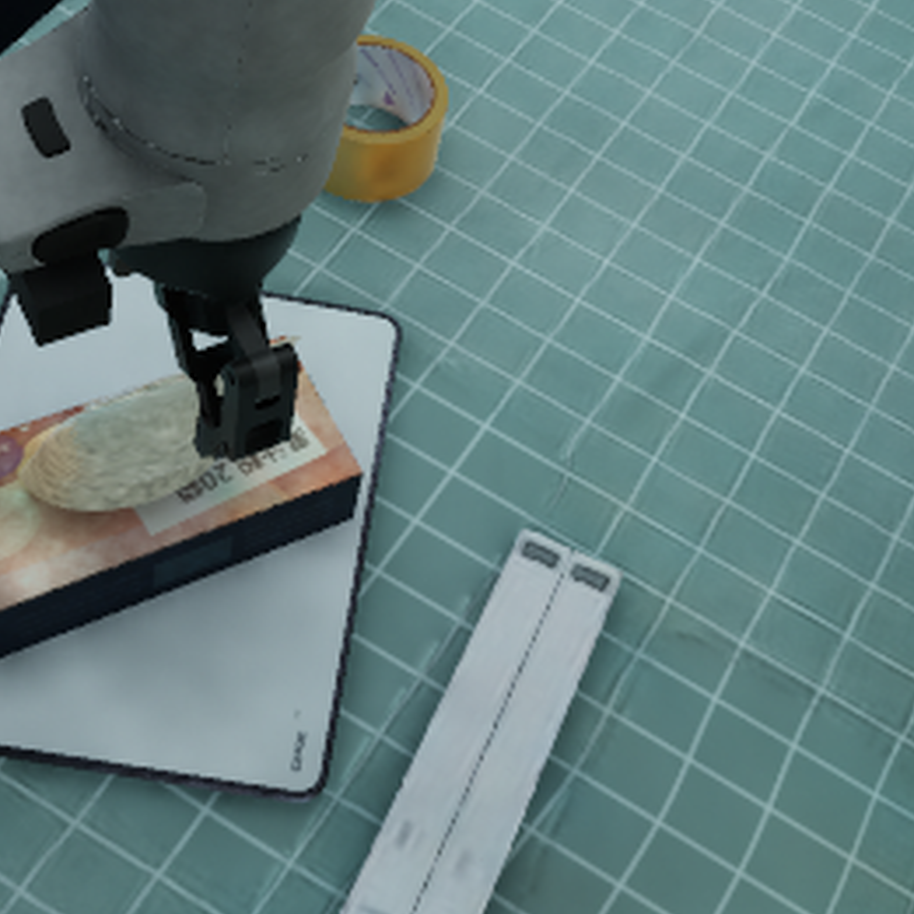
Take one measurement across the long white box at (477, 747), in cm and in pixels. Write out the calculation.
Actual span ≈ 6.0 cm
Edges: (428, 725), (538, 776)
Span in pixels = sqrt((538 - 428)^2 + (776 - 725)^2) = 121 px
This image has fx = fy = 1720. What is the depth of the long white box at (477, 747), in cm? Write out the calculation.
Distance = focal length * actual span / span in pixels = 1720 * 6.0 / 121 = 85.3 cm
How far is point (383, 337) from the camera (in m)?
1.005
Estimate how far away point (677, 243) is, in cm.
110.2
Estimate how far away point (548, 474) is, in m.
0.975
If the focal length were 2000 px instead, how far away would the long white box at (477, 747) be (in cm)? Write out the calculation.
Distance = focal length * actual span / span in pixels = 2000 * 6.0 / 121 = 99.2 cm
